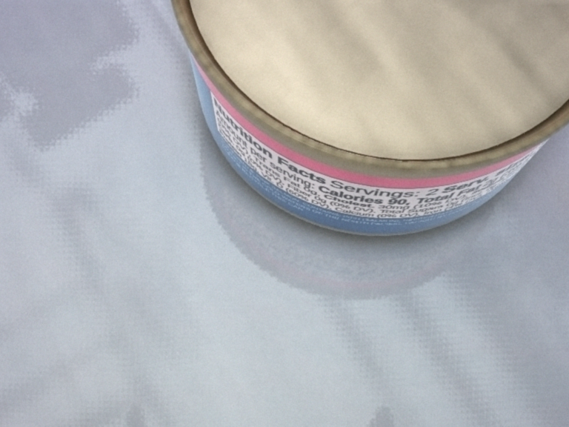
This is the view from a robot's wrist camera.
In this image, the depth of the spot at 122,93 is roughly 18.6cm.
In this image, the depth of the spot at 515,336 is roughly 17.0cm.
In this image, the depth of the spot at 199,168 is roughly 18.1cm.
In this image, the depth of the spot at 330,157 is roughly 13.3cm.
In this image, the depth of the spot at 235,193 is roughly 17.9cm.
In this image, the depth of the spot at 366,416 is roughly 16.4cm.
